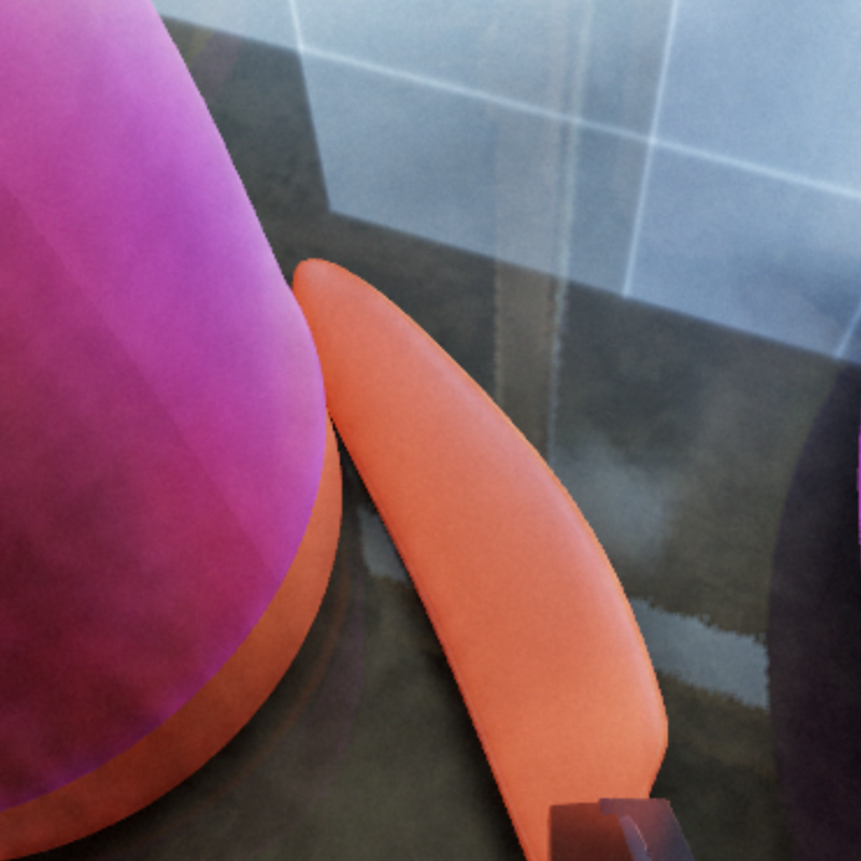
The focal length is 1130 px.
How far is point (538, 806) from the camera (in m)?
0.12
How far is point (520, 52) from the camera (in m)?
0.18
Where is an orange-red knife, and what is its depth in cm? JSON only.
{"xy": [431, 429], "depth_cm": 13.9}
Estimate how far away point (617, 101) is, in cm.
17.3
